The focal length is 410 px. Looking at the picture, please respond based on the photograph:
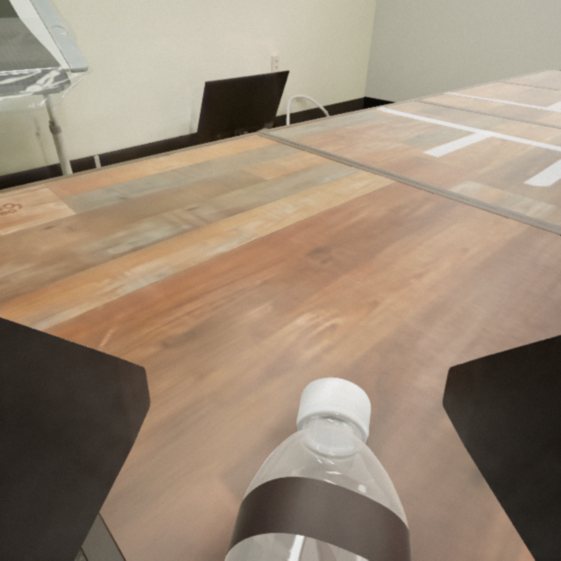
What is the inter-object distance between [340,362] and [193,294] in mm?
122

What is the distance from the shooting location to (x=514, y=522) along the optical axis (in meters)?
0.07

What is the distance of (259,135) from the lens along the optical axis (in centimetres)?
66.1

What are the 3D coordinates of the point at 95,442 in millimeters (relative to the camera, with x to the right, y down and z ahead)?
(-34, 30, 74)

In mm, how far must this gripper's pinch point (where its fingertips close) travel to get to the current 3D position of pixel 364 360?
160

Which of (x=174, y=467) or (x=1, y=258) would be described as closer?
(x=174, y=467)

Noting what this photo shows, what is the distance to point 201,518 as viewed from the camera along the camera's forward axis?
174 millimetres

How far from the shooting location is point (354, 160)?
56.5 cm

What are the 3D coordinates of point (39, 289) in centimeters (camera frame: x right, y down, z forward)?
(-18.1, 0.7, 30.6)

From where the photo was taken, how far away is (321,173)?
522 mm

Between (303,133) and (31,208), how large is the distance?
16.83 inches

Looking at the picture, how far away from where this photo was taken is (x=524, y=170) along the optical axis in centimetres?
55.0

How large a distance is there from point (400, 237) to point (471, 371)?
312mm

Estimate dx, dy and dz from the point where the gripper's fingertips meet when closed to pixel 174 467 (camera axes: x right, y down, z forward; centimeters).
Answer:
(-5.4, 6.3, 9.1)

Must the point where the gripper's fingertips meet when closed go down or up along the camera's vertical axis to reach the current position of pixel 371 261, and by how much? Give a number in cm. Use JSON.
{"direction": "up", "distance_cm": 4.2}

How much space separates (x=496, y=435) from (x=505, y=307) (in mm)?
254

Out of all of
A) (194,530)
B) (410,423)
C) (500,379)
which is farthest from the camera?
(410,423)

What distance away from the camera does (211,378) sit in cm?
23.8

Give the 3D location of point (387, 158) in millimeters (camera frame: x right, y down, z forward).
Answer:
(152, -175, 581)

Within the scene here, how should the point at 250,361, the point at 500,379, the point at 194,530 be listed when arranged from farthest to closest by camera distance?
the point at 250,361 → the point at 194,530 → the point at 500,379

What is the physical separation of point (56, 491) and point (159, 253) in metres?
0.30

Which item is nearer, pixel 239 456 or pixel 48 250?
pixel 239 456

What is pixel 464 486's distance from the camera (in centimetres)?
18.8

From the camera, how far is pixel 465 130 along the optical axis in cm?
71.8

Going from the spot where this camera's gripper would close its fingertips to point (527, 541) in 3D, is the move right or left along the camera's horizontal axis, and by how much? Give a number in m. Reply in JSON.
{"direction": "right", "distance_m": 0.039}

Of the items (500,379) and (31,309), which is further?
(31,309)
